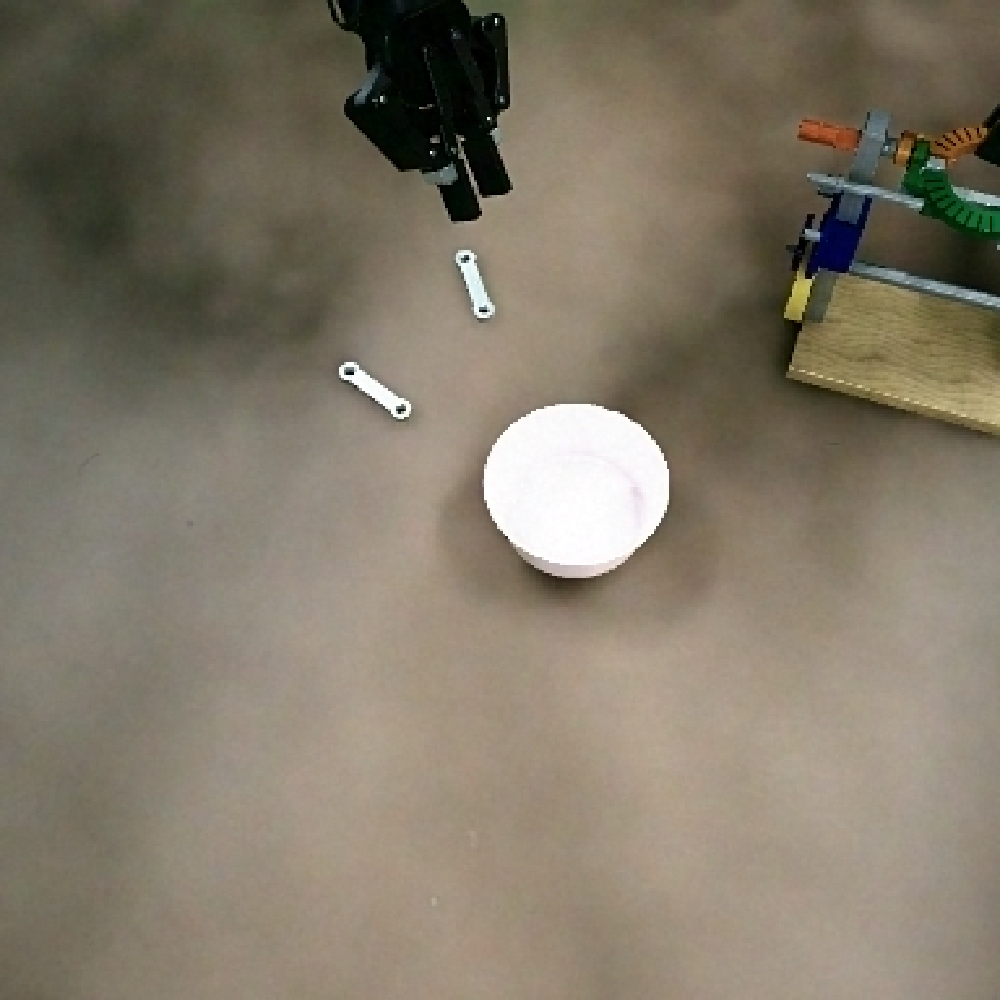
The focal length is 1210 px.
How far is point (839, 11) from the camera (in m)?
1.05
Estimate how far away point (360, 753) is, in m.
0.75
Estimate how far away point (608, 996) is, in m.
0.68
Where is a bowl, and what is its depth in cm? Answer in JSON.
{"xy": [540, 490], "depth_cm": 83.3}
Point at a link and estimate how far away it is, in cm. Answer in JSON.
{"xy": [397, 402], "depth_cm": 87.0}
